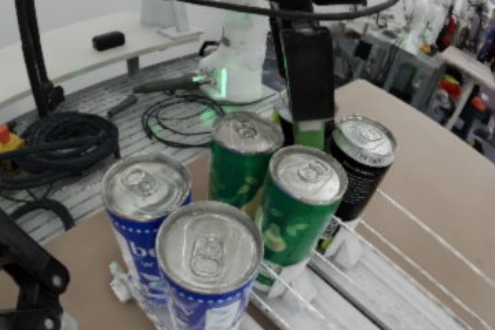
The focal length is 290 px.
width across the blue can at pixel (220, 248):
4.9 centimeters
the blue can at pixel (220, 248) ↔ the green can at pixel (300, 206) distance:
5.6 centimeters
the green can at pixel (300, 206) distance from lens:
16.3 centimeters
